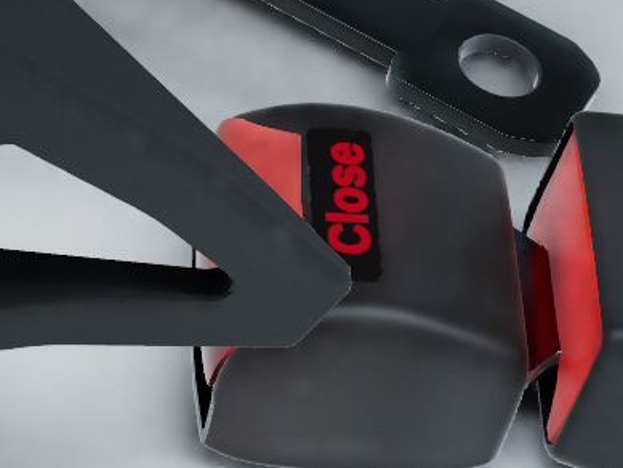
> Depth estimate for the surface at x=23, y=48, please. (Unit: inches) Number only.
12.4
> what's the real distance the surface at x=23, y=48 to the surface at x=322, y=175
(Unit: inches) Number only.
4.1
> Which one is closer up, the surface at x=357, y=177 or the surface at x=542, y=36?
surface at x=357, y=177
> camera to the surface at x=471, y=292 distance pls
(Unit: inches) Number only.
16.0
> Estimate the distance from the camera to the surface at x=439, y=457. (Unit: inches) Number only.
16.2
